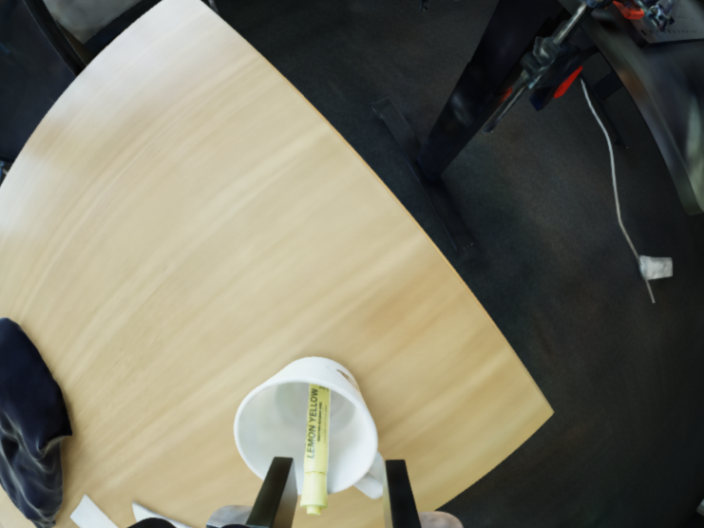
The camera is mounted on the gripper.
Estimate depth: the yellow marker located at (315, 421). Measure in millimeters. roughly 208 millimeters
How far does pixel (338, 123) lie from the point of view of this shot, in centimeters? roughly 102.4 centimeters
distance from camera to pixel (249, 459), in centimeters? roughly 17.7 centimeters
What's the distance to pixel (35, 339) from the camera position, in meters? roughly 0.264 meters
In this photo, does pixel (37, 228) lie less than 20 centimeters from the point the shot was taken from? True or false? false
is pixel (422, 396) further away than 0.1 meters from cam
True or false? true
